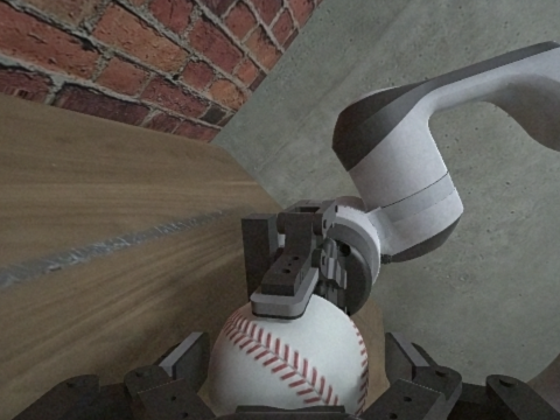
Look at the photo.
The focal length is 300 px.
What's the depth of the spot at (373,181) in this frame?
309 mm

Could you work out the distance between the spot at (21,387) and the spot at (168,384)?
189 mm

Relative to the camera, is the spot at (21,387) nearer than the spot at (519,240)?
yes

Relative to the camera, is the spot at (456,333) nearer than the spot at (168,113)?
no

How far does the camera sit from the spot at (168,384)?
85 mm

Please tell me the depth of the spot at (555,33) as seen from the camera.
737 mm

